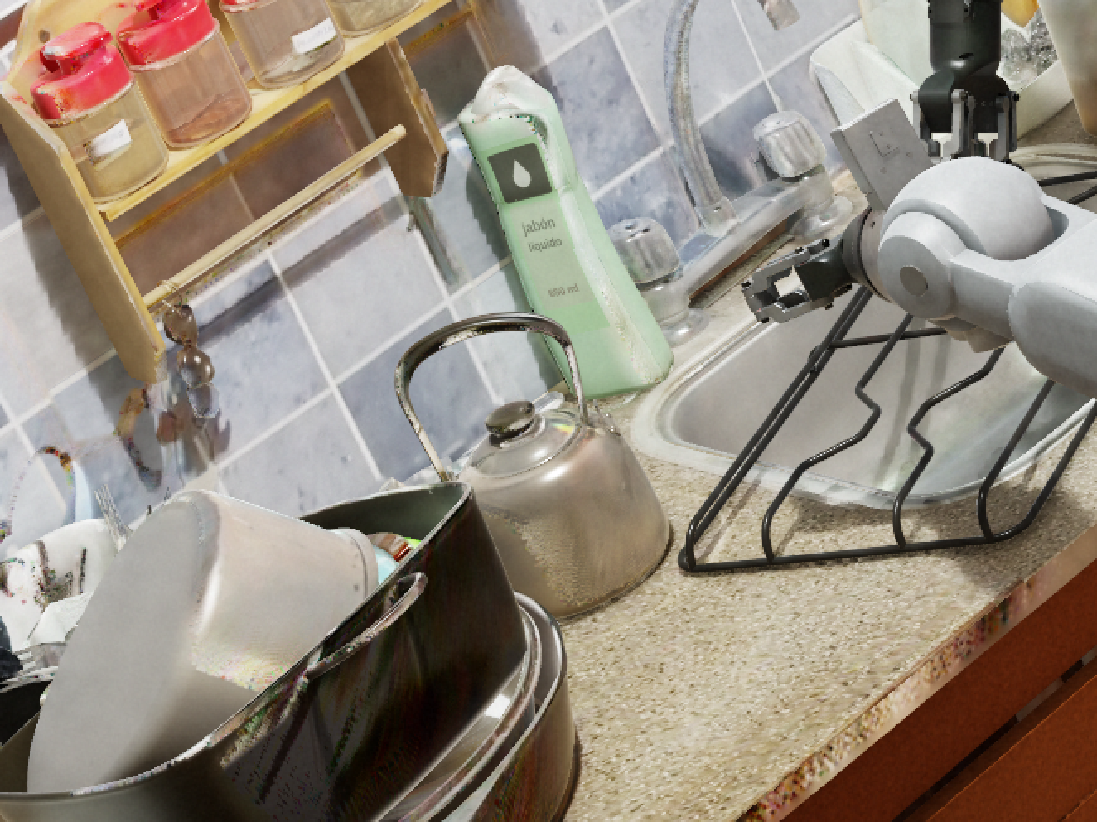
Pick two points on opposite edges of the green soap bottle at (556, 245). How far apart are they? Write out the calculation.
Actual size: about 7.1 cm
Edges: (515, 265), (602, 224)
Size in the image = sqrt((602 - 515)^2 + (265 - 224)^2) = 96 px
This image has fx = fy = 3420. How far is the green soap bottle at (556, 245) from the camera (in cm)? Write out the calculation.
Distance = focal length * actual size / size in the image = 3420 * 7.1 / 96 = 252.9 cm
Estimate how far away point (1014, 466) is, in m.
2.192
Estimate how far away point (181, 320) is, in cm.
232.5
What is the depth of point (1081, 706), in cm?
213.9
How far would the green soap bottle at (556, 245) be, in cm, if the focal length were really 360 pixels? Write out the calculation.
Distance = focal length * actual size / size in the image = 360 * 7.1 / 96 = 26.6 cm
